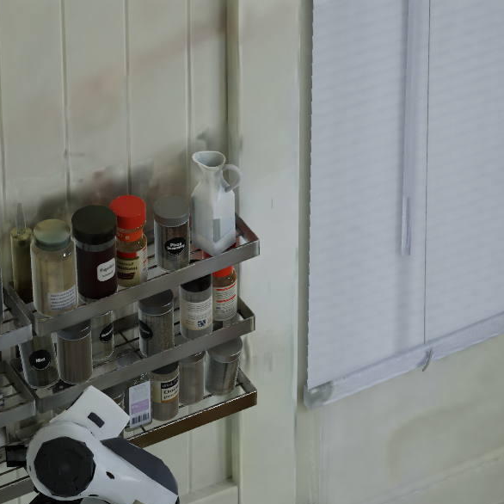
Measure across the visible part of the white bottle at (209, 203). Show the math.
Actual size ~ 5.4 cm
Endpoints: (190, 203), (234, 204)
Apparent size = sqrt((234 - 190)**2 + (204 - 203)**2) = 44 px
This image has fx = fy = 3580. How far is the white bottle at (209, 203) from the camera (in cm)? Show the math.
Depth = focal length * actual size / apparent size = 3580 * 5.4 / 44 = 439.4 cm
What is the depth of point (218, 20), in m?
4.305
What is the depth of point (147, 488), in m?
4.113
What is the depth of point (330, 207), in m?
4.744
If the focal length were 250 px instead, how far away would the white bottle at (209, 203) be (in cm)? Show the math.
Depth = focal length * actual size / apparent size = 250 * 5.4 / 44 = 30.7 cm
